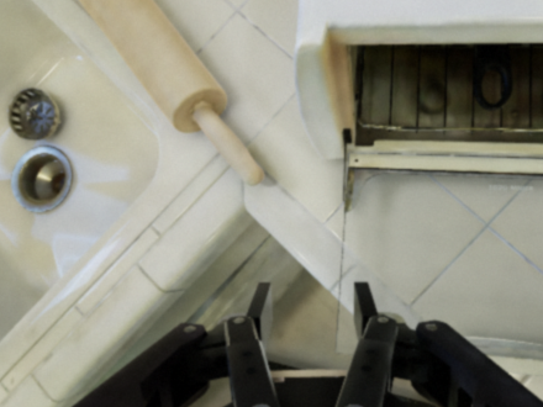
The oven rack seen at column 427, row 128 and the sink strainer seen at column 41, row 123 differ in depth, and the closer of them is the oven rack.
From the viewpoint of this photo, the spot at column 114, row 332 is three hundred ninety millimetres away.
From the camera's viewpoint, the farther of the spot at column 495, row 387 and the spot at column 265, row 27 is the spot at column 265, row 27.
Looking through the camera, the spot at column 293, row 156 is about three hundred seventy-two millimetres away.
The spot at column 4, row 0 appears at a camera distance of six hundred eleven millimetres.
